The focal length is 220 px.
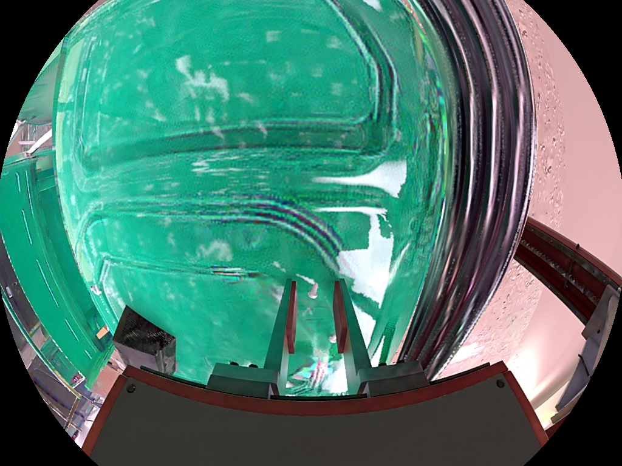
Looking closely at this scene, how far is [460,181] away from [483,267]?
2.25 inches

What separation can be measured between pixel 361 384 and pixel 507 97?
149 millimetres

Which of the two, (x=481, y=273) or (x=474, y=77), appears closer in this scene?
(x=474, y=77)

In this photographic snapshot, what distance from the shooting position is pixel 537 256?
39.7 centimetres

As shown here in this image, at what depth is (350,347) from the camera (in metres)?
0.088

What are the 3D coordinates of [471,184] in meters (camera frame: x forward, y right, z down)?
(0.105, 0.097, -0.029)

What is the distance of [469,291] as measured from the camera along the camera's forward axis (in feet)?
0.378

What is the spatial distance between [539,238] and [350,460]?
74.6cm

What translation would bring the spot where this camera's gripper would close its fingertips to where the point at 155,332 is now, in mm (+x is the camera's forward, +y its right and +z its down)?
(18, -155, 56)

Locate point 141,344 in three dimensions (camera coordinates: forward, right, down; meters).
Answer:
(0.140, -0.157, 0.103)

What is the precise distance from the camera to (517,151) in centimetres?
6.8

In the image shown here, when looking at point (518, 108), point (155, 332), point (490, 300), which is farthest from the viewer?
point (155, 332)

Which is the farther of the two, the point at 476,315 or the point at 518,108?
the point at 476,315

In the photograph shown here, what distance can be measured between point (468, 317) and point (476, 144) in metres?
0.108

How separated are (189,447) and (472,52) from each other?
8.01 inches

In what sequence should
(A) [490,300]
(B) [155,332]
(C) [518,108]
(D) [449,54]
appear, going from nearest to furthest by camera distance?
(C) [518,108]
(D) [449,54]
(A) [490,300]
(B) [155,332]

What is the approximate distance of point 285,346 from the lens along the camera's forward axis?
96 millimetres

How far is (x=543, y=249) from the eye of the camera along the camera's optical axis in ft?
1.208

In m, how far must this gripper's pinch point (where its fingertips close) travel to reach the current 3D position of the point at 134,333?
0.178

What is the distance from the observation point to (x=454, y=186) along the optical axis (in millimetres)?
120

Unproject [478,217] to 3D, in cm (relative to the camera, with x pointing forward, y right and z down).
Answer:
(10.4, 10.1, -0.9)

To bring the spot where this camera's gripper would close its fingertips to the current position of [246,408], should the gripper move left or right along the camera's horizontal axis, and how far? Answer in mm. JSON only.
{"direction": "left", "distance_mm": 23}

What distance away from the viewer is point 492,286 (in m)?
0.096

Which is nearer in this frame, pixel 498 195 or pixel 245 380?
pixel 245 380

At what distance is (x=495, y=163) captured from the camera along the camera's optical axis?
0.083m

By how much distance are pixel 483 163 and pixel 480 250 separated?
52mm

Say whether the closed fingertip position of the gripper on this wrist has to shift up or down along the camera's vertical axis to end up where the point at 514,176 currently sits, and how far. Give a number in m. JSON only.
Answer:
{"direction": "up", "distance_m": 0.070}
